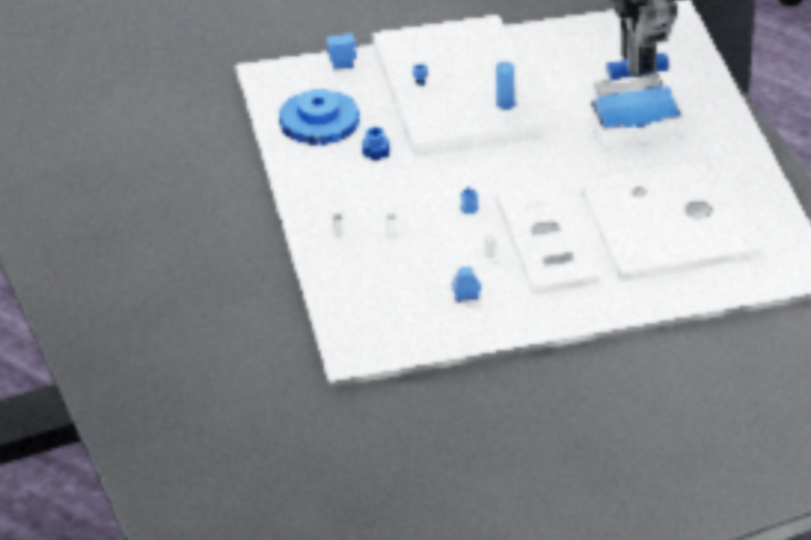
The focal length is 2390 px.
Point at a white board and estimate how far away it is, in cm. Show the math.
Position in the image: (693, 200)
Edges: (282, 223), (763, 135)
Apparent size = sqrt((763 - 282)^2 + (223 - 135)^2) = 489 px
Actual size ≈ 38.3 cm
Depth = focal length * actual size / apparent size = 2390 * 38.3 / 489 = 187.2 cm
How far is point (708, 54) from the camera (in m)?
1.977
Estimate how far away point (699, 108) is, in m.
1.923
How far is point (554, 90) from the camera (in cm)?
192.9
